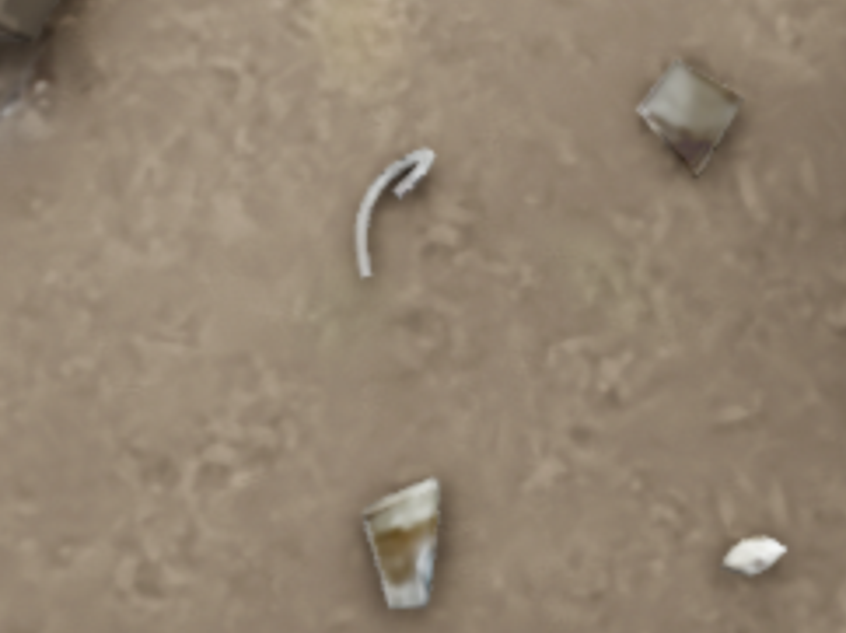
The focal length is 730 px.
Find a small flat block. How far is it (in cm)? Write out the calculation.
Position in the image: (683, 124)
Endpoints: (647, 95), (720, 137)
Size in pixels = √((720 - 647)² + (137 - 95)²) = 84 px
Physical size ≈ 4.6 cm
Depth = focal length × physical size / size in pixels = 730 × 4.6 / 84 = 40.0 cm
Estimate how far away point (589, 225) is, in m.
0.403
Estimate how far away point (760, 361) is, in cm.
39.9
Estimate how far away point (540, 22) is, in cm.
41.4
